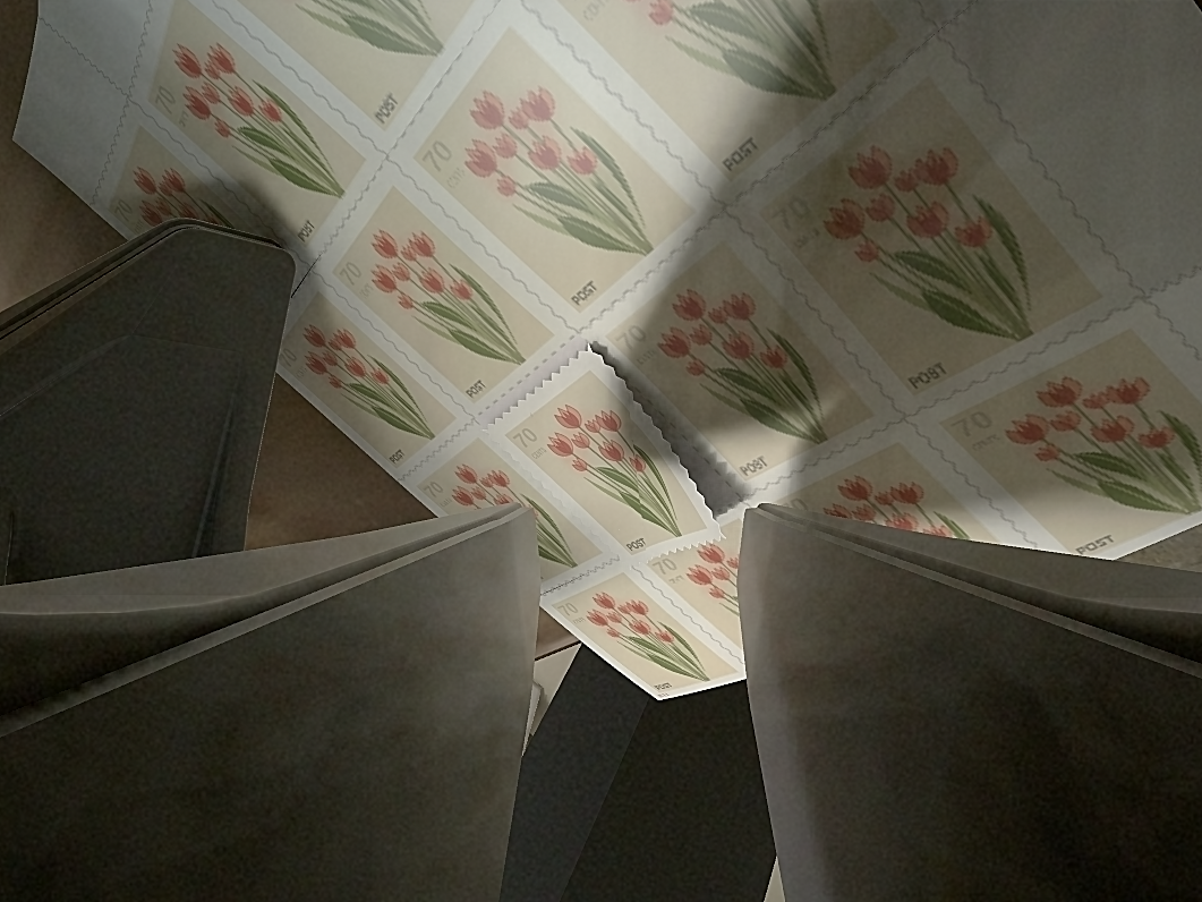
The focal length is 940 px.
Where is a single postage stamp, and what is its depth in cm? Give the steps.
Pixel: (653, 505)
Edges: (539, 387), (669, 550)
Size in pixels = sqrt((669 - 539)**2 + (550 - 387)**2) = 208 px
Actual size ~ 2.5 cm
Depth = focal length * actual size / size in pixels = 940 * 2.5 / 208 = 11.3 cm
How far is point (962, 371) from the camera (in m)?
0.081
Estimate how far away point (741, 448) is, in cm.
9.8
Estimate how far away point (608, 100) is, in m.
0.078
